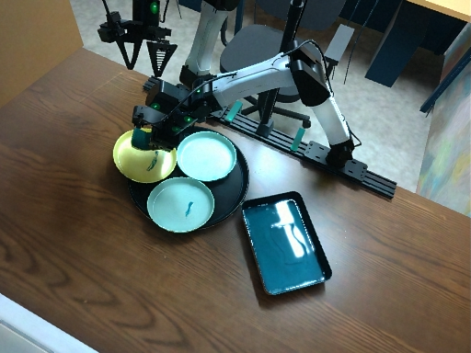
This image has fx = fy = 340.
(1) Tell me the width of the pale green plate near (164,207) in the real world. Use inches.
Solution: 7.3
(2) what is distance of the pale green plate near (164,207) to the camera
Use inches.
Solution: 37.1
